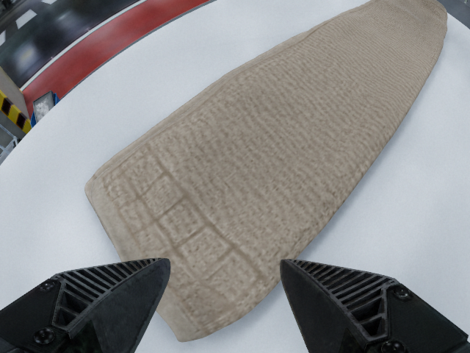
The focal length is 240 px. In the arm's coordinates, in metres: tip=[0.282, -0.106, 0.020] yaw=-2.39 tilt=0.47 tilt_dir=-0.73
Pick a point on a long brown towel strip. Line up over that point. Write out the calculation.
Long brown towel strip: at (219, 173)
Where the gripper would land: (230, 270)
Offset right in the image: about -0.010 m
Offset up in the image: about 0.073 m
Image right, in the arm's axes = (cos(yaw), sin(yaw)) = (cos(-2.39), sin(-2.39)) = (-0.731, -0.683)
Image up, in the arm's axes = (-sin(yaw), cos(yaw)) = (0.683, -0.731)
Move = offset right * image right + offset up * image up = -0.010 * (-0.731, -0.683) + 0.073 * (0.683, -0.731) = (0.057, -0.047) m
Target = tip + move = (0.282, -0.106) + (0.057, -0.047) = (0.339, -0.153) m
Length of the move = sqrt(0.057^2 + (-0.047)^2) = 0.074 m
Lined up to begin with (within 0.02 m)? 0.074 >= 0.02, so no
